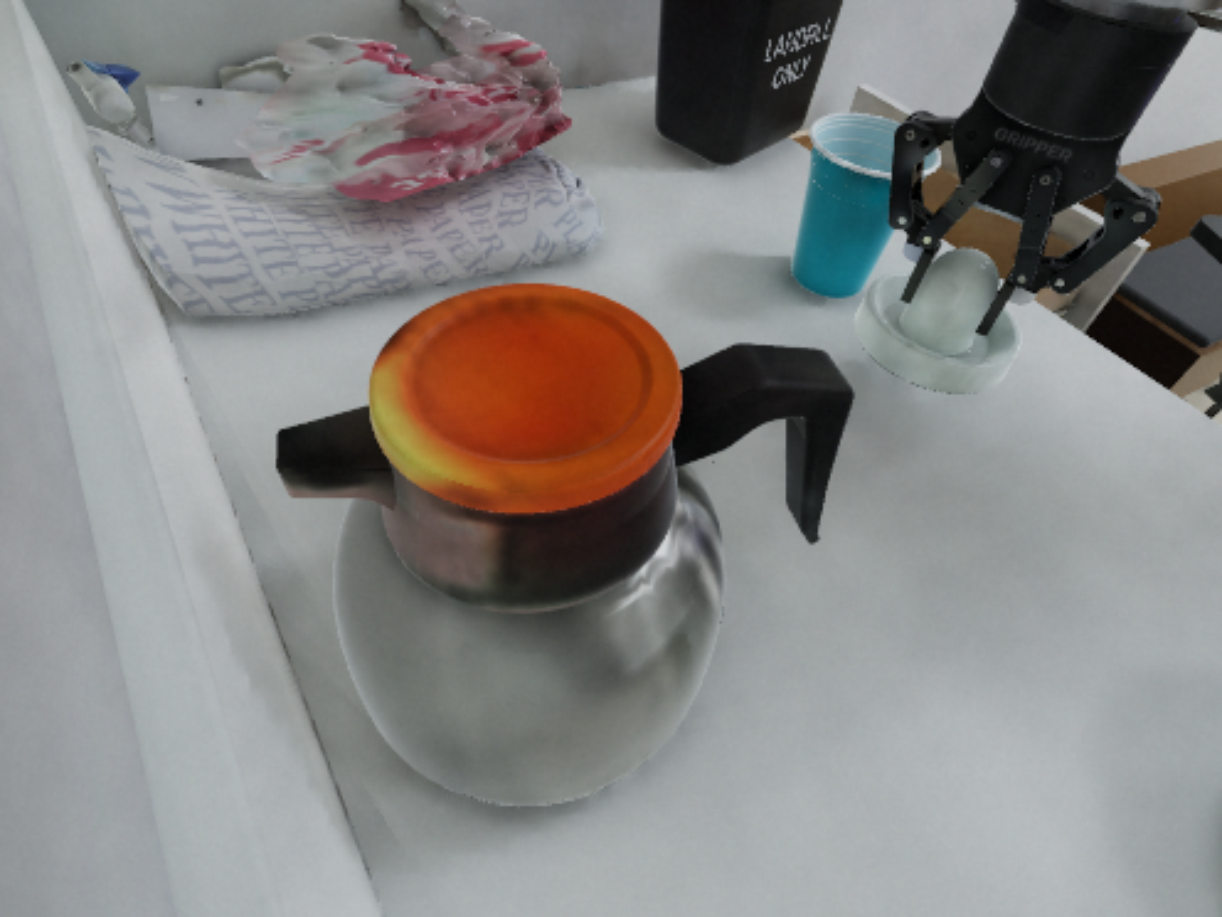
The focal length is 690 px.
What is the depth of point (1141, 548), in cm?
42.7
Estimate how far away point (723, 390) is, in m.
0.23
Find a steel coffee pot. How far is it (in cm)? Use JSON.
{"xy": [580, 696], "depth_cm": 22.3}
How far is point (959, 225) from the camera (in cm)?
92.2
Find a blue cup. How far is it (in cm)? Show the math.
Position in the image: (848, 250)
Endpoints: (835, 298), (860, 113)
Size in pixels = sqrt((860 - 835)^2 + (298 - 113)^2) = 187 px
Physical size ≈ 13.8 cm
Distance = focal length * physical size / size in pixels = 690 * 13.8 / 187 = 50.9 cm
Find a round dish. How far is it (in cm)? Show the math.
Position in the image: (944, 363)
Endpoints: (920, 283), (960, 394)
Size in pixels = sqrt((960 - 920)^2 + (394 - 283)^2) = 118 px
Physical size ≈ 7.2 cm
Distance = focal length * physical size / size in pixels = 690 * 7.2 / 118 = 42.1 cm
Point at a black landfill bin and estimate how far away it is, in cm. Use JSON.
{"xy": [764, 50], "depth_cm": 60.6}
